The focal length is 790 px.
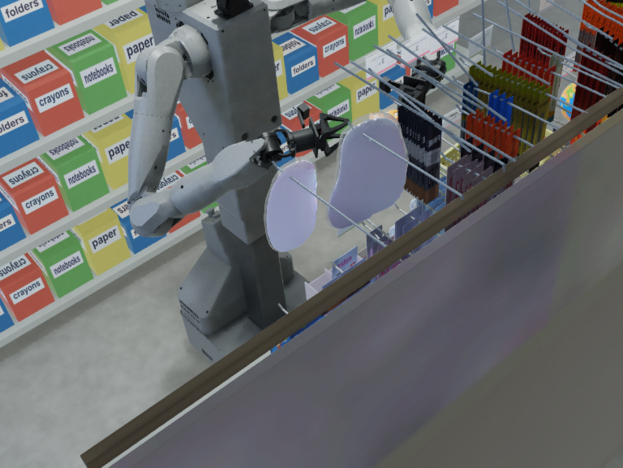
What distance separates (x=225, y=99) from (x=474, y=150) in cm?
102.4

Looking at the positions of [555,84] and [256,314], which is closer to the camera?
[555,84]

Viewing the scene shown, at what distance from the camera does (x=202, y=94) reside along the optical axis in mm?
2428

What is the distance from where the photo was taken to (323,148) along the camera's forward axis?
2148 millimetres

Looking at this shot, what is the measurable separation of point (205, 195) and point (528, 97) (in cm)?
91.2

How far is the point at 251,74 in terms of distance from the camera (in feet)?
7.616

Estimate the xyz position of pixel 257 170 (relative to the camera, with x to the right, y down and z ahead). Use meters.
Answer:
(-0.144, -0.169, 2.106)

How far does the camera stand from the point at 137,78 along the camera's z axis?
2258mm

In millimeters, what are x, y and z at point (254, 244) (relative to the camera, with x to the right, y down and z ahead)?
(-206, 37, 2848)

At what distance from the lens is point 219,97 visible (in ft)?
7.721

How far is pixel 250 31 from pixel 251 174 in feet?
1.421

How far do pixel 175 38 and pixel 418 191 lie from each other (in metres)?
0.961

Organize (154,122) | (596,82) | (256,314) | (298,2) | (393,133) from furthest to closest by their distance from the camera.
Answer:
(256,314) → (298,2) → (154,122) → (596,82) → (393,133)

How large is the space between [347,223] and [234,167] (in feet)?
1.816

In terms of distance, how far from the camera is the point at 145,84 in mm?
2265

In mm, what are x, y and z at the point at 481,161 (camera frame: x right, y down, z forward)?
(328, -140, 1540)

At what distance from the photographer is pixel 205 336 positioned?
319.6cm

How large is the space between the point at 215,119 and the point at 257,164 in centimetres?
42.6

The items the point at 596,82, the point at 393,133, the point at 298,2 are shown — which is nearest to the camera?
the point at 393,133

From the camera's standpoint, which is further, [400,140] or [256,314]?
[256,314]

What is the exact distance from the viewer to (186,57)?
225.4 cm

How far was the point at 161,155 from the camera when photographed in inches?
89.13

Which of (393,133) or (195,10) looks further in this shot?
(195,10)
